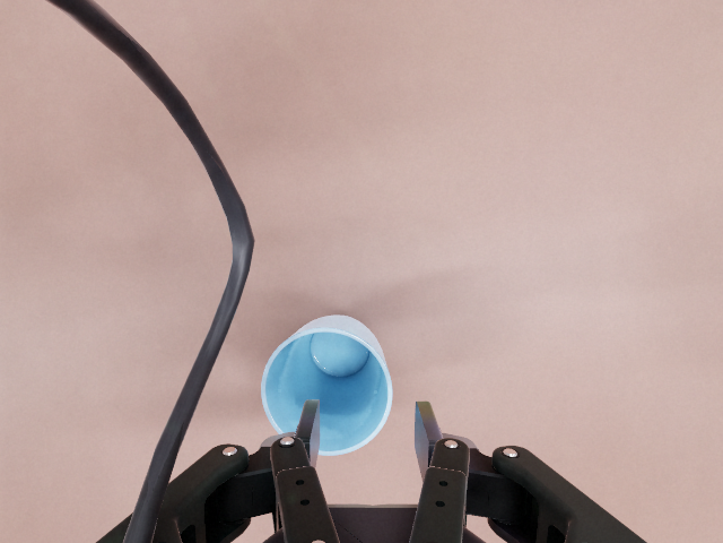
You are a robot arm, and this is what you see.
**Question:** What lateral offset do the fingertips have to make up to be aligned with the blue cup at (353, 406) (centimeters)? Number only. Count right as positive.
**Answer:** -0.8

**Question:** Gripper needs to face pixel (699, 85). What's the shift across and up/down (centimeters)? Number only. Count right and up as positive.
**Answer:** 26.3, 19.8

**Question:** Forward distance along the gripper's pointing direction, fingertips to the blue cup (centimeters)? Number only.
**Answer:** 11.0

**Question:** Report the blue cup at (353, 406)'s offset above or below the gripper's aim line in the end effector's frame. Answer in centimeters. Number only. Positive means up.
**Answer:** -4.2

